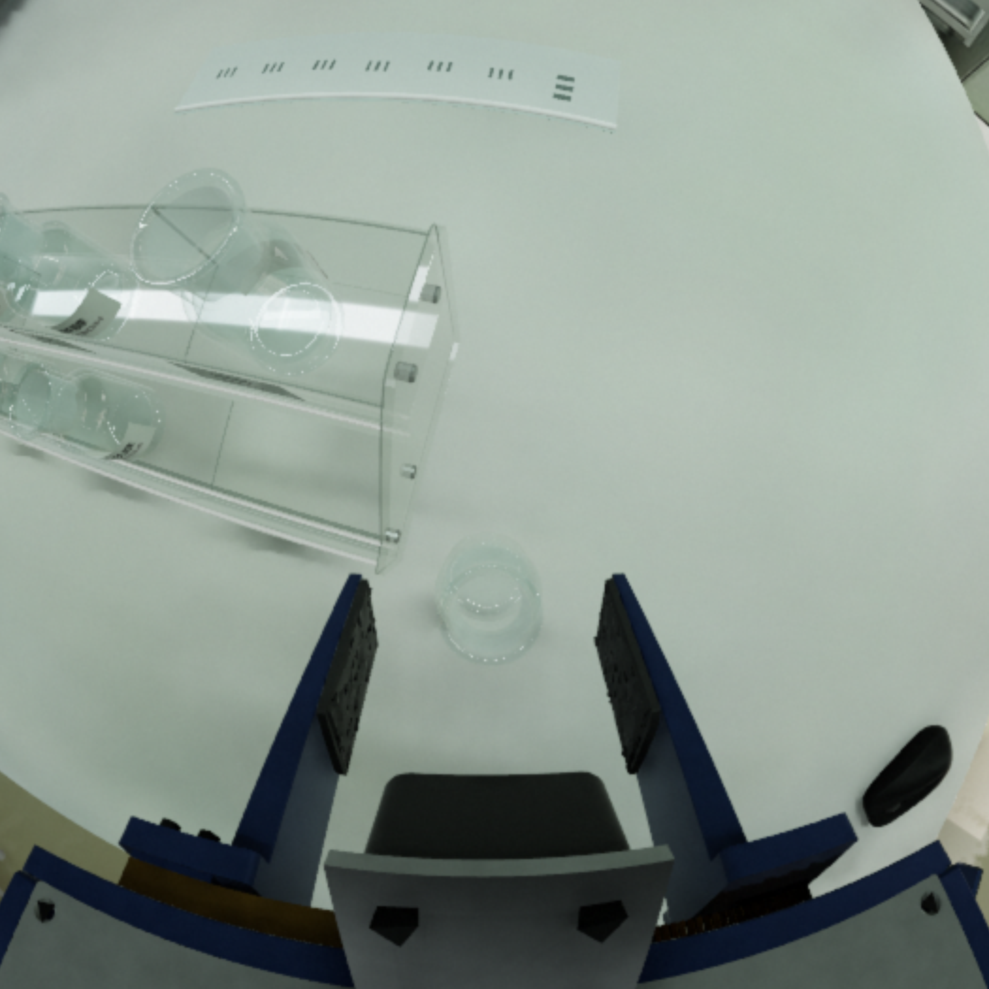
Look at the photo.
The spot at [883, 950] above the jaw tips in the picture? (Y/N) N.
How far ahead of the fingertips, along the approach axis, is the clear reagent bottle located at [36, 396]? ~5.4 centimeters.
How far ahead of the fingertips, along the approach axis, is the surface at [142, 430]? ~9.5 centimeters.
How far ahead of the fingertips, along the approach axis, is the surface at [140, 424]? ~9.3 centimeters.
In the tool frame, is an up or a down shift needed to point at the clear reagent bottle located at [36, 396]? Up.
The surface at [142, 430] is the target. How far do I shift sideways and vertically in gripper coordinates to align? 17.9 centimeters left, 3.0 centimeters up.
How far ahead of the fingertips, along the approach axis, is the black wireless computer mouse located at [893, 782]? ~0.6 centimeters.
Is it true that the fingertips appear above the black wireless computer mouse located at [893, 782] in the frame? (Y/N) Y.
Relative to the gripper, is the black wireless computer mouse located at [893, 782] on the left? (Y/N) N.
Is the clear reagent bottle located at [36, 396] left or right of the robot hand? Left.
